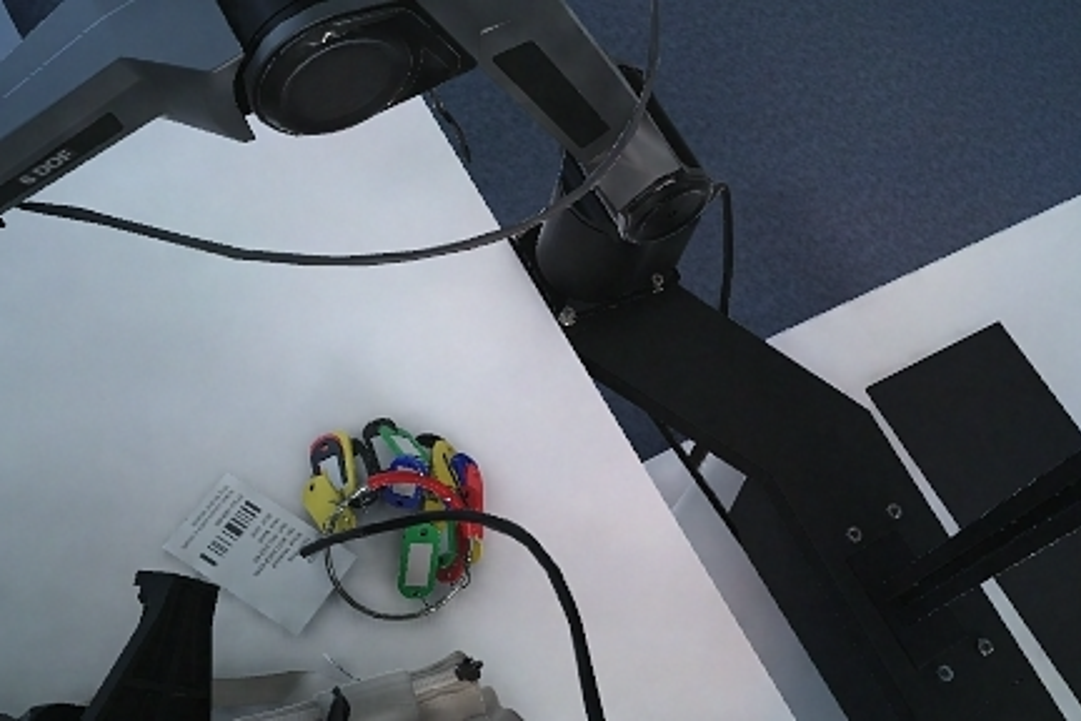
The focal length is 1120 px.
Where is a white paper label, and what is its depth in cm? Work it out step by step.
Position in the image: (271, 574)
Opposite edges: (195, 509), (327, 597)
Span in pixels = √((327 - 195)² + (597 - 509)²) = 159 px
True span ≈ 9.0 cm
Distance = focal length × true span / span in pixels = 1120 × 9.0 / 159 = 63.4 cm
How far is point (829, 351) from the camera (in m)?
0.799
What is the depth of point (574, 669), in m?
0.640
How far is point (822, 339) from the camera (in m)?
0.803
